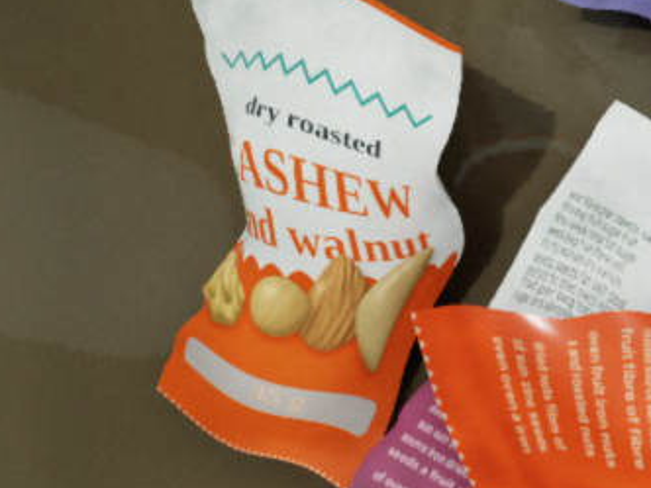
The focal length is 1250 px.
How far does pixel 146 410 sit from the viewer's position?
1.054ft

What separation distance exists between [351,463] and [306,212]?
0.063 meters

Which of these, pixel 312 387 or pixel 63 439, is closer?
pixel 312 387

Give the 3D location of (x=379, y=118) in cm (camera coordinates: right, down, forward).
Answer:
(1.0, -2.3, 23.2)

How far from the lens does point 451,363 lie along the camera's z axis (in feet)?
0.691

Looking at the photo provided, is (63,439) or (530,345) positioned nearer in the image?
(530,345)

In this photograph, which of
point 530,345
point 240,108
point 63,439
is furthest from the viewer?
point 63,439

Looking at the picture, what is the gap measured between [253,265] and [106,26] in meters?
0.137

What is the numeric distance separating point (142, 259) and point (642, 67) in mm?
145

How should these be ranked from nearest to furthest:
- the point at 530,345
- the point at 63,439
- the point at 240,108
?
1. the point at 530,345
2. the point at 240,108
3. the point at 63,439

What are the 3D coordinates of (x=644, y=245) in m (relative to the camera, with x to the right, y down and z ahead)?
(0.060, 0.000, 0.231)

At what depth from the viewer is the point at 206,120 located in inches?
13.06

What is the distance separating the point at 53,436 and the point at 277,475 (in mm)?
79

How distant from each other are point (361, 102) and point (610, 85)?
59 millimetres

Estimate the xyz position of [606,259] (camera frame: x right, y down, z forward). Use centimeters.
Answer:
(5.3, 0.3, 23.2)

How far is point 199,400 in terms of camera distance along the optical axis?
0.282m

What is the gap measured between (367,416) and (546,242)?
0.059 m

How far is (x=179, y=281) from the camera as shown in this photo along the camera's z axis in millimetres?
324

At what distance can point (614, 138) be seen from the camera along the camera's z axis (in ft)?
0.824

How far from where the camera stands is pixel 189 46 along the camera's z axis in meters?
0.342

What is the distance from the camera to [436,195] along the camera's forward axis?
9.37 inches

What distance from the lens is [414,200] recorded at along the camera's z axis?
0.780 feet
